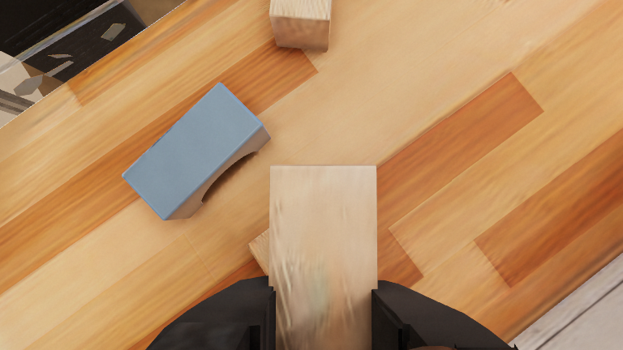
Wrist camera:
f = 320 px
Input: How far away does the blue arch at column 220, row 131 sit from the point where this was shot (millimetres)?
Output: 143
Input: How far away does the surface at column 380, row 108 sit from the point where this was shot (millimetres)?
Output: 173
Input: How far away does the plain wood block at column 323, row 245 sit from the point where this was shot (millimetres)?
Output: 84
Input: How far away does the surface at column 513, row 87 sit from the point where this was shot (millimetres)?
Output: 173
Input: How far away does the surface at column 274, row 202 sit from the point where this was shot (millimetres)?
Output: 85
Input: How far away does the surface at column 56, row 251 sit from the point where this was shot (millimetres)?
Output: 169
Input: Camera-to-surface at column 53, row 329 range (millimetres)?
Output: 165
